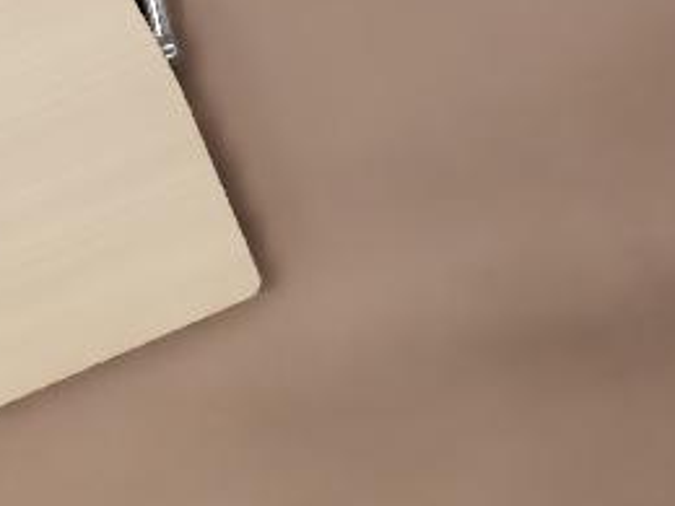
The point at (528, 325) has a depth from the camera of 35.1 centimetres.
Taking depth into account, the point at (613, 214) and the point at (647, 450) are 7.6 centimetres apart.
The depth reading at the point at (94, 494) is 33.3 centimetres.
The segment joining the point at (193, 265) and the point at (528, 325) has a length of 10.6 centimetres.
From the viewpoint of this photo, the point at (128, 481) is 33.5 centimetres away.
